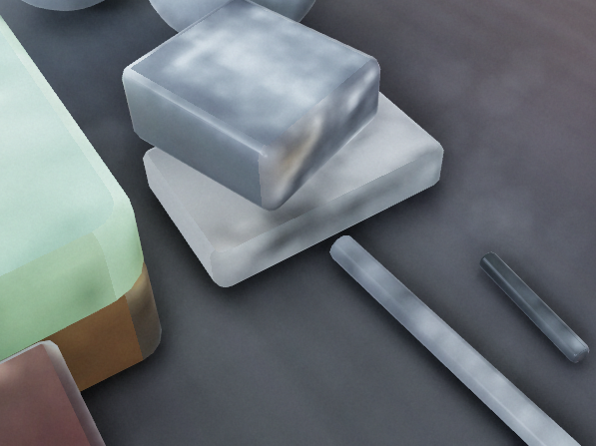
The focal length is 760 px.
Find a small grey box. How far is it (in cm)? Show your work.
Position in the image: (215, 111)
Endpoints: (162, 43), (343, 147)
Size in pixels = √((343 − 162)² + (147 − 43)²) = 209 px
Physical size ≈ 5.1 cm
Depth = focal length × physical size ÷ size in pixels = 760 × 5.1 ÷ 209 = 18.5 cm
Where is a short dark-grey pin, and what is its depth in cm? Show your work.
Position in the image: (527, 301)
Endpoints: (482, 256), (583, 358)
Size in pixels = √((583 − 482)² + (358 − 256)²) = 144 px
Physical size ≈ 3.0 cm
Depth = focal length × physical size ÷ size in pixels = 760 × 3.0 ÷ 144 = 15.8 cm
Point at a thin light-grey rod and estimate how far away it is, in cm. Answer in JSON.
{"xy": [552, 435], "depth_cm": 13.9}
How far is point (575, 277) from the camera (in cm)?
17.1
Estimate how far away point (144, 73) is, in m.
0.180
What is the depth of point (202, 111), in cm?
17.0
